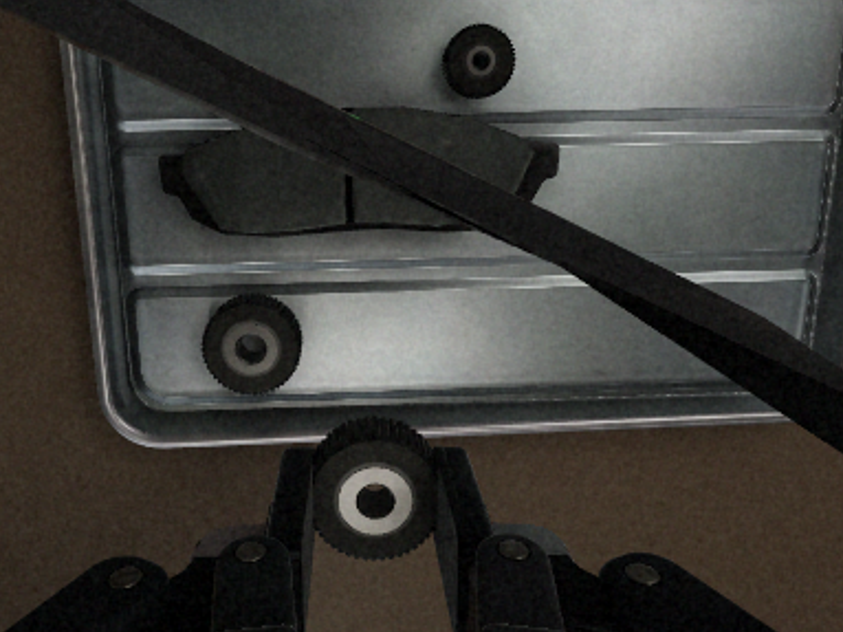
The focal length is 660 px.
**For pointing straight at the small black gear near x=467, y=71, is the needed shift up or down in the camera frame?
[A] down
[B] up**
[B]

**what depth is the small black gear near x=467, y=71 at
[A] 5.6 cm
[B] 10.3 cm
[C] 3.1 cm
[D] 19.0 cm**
[D]

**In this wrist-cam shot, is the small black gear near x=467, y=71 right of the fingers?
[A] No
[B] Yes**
[B]

